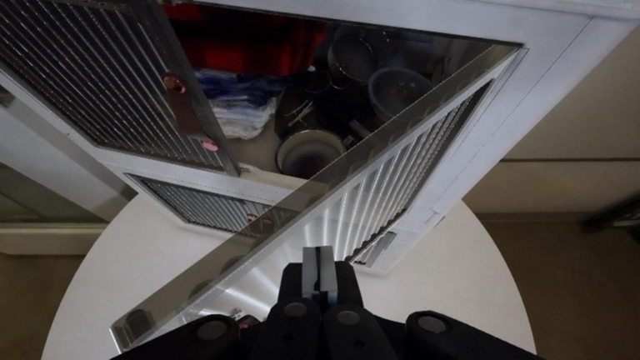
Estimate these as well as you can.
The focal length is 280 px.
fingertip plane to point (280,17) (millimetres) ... 203
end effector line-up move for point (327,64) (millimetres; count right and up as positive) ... (+12, +176)
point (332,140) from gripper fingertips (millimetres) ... 285
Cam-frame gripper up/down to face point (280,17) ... up
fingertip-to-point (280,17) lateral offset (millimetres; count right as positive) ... -41
